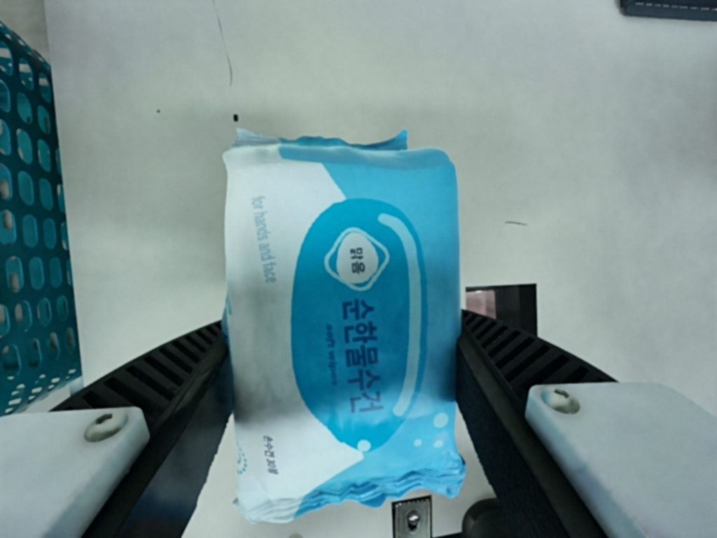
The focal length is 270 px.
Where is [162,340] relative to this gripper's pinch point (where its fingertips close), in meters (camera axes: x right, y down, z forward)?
(-0.149, 0.027, 0.091)

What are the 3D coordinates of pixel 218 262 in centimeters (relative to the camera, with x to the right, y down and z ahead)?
(-11.2, -0.5, 22.0)

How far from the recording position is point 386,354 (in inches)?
3.49

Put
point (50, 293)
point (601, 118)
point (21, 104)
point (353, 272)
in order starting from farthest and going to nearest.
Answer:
point (21, 104), point (601, 118), point (50, 293), point (353, 272)

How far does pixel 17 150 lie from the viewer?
0.212 m

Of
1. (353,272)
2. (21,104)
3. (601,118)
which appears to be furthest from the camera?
(21,104)

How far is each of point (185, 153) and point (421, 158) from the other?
20.1cm

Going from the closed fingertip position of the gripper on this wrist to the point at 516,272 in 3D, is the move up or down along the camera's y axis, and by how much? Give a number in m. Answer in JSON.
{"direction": "up", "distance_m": 0.026}

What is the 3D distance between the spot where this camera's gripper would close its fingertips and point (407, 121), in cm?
19.7

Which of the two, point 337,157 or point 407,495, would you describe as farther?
point 407,495

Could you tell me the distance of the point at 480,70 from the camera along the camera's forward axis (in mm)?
243

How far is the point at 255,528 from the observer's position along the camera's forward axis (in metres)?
0.228

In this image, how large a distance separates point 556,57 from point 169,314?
40.5 cm

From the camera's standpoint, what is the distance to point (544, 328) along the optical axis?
256mm

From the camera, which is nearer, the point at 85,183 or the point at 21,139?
the point at 85,183

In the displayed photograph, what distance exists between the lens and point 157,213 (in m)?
0.213

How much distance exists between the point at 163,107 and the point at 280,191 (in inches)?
8.11

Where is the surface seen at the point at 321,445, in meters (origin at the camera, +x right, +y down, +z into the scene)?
(-0.012, 0.056, 0.087)

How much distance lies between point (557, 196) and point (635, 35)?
0.571ft

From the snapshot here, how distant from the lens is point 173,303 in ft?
0.710

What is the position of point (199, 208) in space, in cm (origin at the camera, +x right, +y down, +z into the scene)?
(-12.6, -4.8, 21.7)

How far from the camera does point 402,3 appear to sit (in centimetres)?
23.3

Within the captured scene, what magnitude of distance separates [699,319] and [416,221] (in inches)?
14.95

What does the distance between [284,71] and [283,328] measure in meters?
0.229

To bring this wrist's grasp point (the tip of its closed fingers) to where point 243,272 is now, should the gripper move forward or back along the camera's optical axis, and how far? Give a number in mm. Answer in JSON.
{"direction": "back", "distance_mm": 42}

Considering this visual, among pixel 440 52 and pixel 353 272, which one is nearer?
pixel 353 272

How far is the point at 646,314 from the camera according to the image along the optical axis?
0.269 m
